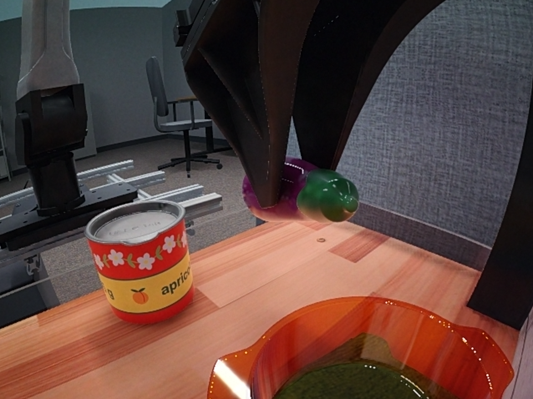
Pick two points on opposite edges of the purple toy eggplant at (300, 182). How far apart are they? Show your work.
Actual size ≈ 2.9 cm
Edges: (299, 221), (301, 159)
Apparent size = √((301 − 299)² + (221 − 159)²) = 62 px
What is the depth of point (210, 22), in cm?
9.0
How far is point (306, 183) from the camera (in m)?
0.12
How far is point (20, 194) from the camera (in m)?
0.49
